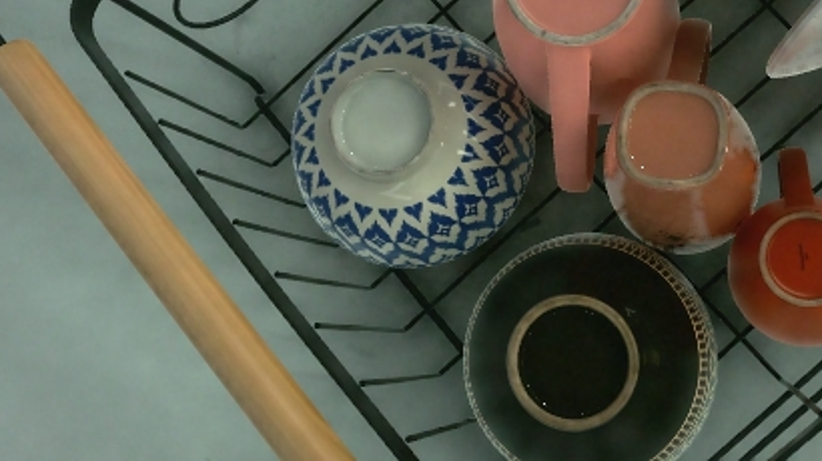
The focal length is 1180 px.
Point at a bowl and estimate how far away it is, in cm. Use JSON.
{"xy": [638, 337], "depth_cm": 47.4}
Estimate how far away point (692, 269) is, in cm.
55.9
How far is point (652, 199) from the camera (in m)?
0.466
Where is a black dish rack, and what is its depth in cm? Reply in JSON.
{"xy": [77, 141], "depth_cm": 40.6}
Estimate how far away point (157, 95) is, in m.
0.625
